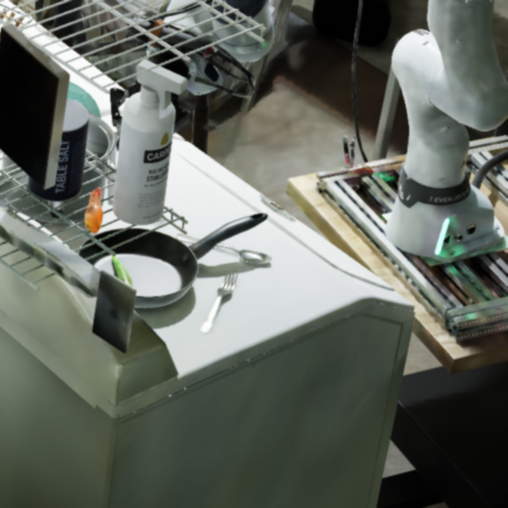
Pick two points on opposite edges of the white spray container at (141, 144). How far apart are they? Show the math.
Real span ≈ 7.8 cm
Edge pixels: (119, 140), (170, 150)
Apparent span = √((170 - 119)² + (150 - 140)²) = 52 px
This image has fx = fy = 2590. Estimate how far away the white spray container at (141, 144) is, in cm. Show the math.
Depth = focal length × real span / apparent span = 2590 × 7.8 / 52 = 388.5 cm
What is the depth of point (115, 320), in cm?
363.7
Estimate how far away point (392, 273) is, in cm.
469.1
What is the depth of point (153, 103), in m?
3.837
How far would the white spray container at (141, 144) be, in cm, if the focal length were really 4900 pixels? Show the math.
Depth = focal length × real span / apparent span = 4900 × 7.8 / 52 = 735.0 cm
